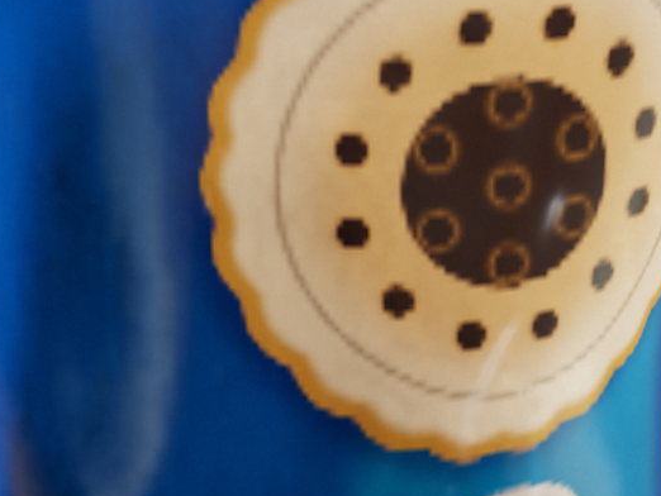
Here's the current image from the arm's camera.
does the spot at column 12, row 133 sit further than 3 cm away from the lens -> Yes.
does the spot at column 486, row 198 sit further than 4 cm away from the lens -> Yes.
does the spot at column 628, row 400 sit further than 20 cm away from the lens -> No.
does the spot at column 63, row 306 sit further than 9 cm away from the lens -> No.
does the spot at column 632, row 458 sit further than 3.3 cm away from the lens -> Yes.
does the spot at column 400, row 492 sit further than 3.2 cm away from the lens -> Yes.
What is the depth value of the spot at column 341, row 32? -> 5.3 cm.
